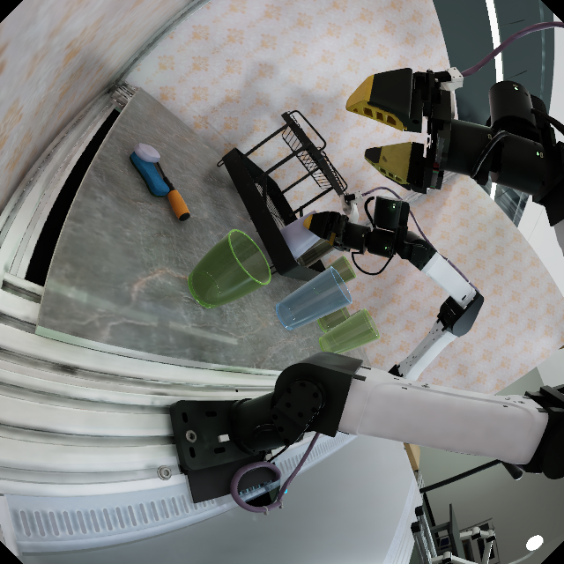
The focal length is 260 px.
how about the spot at x=124, y=143, is it farther than 20 inches from the camera
Answer: No
how about the screwdriver at x=182, y=211, is it farther than 6 inches from the camera
Answer: Yes
how about the blue sponge at x=157, y=185, is it farther than 10 inches from the camera
Answer: Yes
how about the green clear cup at x=237, y=256, is it farther than 10 inches from the camera
Answer: Yes
how about the lilac soap at x=144, y=155, is it farther than 26 inches from the camera
Answer: No
